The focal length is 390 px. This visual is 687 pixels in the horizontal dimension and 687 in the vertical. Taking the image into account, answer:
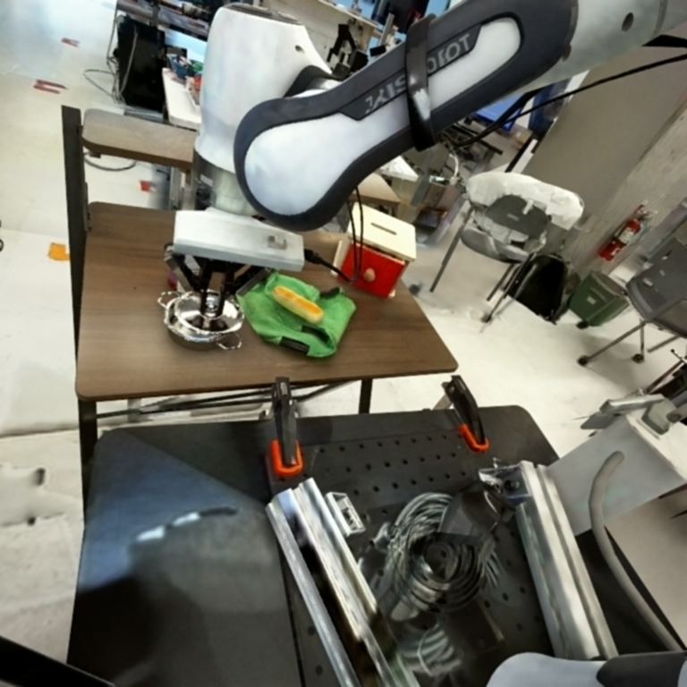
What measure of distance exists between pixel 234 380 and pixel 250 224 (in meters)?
0.235

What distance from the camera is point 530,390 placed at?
6.765 ft

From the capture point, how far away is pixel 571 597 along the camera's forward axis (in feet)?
1.211

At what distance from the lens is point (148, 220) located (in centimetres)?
73.7

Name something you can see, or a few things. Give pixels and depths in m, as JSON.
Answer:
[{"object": "wooden box", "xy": [377, 231], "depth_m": 0.796}, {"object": "bread roll", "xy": [286, 294], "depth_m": 0.670}]

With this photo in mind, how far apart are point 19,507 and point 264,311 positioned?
2.742 ft

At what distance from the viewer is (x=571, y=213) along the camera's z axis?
72.37 inches

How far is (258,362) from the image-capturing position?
23.22 inches

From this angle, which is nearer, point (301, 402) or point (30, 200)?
point (301, 402)

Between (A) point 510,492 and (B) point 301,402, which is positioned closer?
(A) point 510,492

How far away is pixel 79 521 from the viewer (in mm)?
960

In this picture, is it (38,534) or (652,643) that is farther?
(38,534)

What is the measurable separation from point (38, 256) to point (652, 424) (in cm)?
188.8

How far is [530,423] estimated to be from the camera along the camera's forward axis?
0.615m

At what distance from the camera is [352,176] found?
291mm

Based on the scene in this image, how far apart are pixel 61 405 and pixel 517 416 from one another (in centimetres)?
122.4

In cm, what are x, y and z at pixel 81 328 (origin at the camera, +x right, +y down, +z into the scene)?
(-35.4, -2.0, 52.3)

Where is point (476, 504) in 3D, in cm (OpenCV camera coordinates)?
(14.2, 17.1, 41.1)
